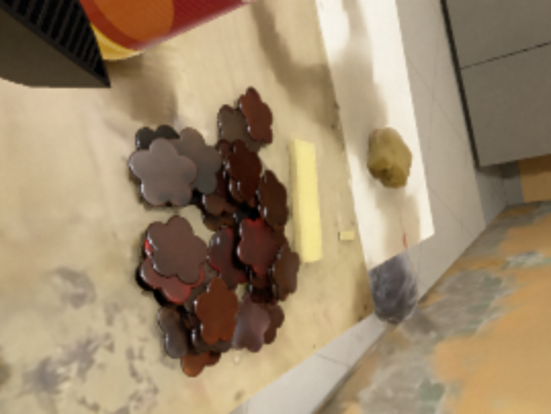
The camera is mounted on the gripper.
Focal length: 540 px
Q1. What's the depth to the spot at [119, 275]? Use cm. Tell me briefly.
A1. It's roughly 30.8 centimetres from the lens.

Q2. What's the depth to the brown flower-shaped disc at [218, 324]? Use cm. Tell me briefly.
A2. It's roughly 33.2 centimetres from the lens.

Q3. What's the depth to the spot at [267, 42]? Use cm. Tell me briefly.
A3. It's roughly 44.4 centimetres from the lens.

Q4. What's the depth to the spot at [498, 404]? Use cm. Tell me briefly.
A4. It's roughly 113.7 centimetres from the lens.

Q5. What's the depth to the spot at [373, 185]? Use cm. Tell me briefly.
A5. It's roughly 54.1 centimetres from the lens.

